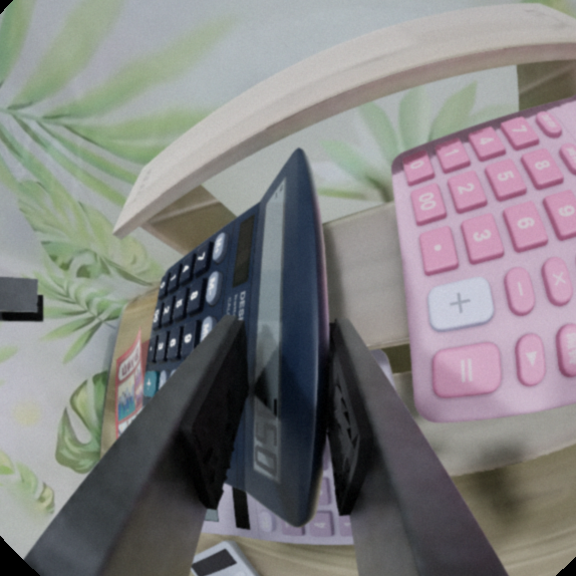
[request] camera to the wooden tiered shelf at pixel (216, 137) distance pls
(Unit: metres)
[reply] Approximately 0.11 metres.
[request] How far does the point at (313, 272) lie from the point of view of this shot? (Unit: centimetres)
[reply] About 6 centimetres from the camera.
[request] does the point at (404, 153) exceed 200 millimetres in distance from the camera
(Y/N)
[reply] N
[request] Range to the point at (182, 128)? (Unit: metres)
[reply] It's roughly 0.19 metres from the lens.
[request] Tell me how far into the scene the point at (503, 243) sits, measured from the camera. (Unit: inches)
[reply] The camera is 3 inches from the point at (503, 243).
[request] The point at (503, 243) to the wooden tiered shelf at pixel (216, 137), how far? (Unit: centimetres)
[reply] 13 centimetres or so.
